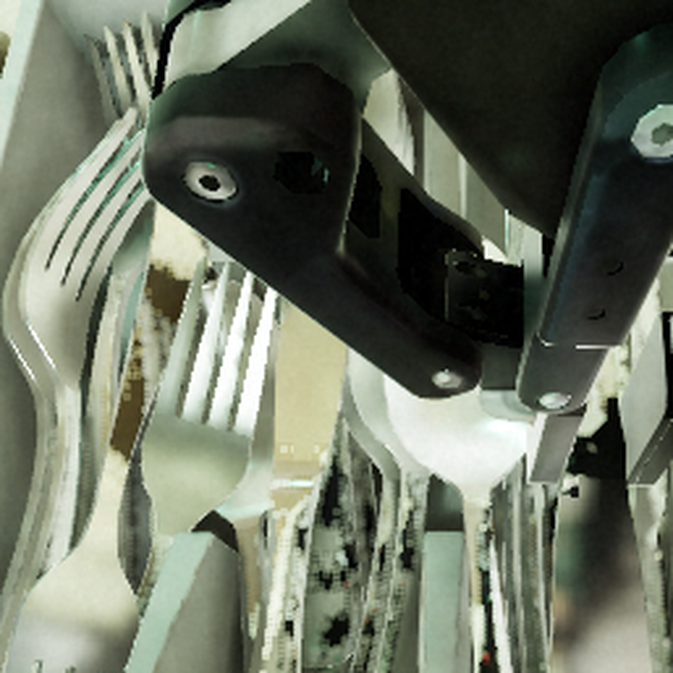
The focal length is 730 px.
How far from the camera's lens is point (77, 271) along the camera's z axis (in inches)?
9.11

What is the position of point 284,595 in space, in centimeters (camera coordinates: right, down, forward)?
(-1.2, 6.3, 16.6)

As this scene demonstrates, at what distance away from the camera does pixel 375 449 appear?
19.2 centimetres

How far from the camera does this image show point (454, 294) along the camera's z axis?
0.118 meters

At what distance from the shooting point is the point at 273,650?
0.526ft

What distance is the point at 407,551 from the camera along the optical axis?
169mm

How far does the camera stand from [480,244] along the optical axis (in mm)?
126

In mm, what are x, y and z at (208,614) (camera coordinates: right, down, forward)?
(-31, 69, 171)

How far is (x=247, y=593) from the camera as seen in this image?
0.176m

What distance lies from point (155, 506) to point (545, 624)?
0.338ft

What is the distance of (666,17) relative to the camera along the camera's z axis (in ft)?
0.224

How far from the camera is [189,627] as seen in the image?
162 mm

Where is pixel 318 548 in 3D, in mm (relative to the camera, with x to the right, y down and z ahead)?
(-4, 55, 180)
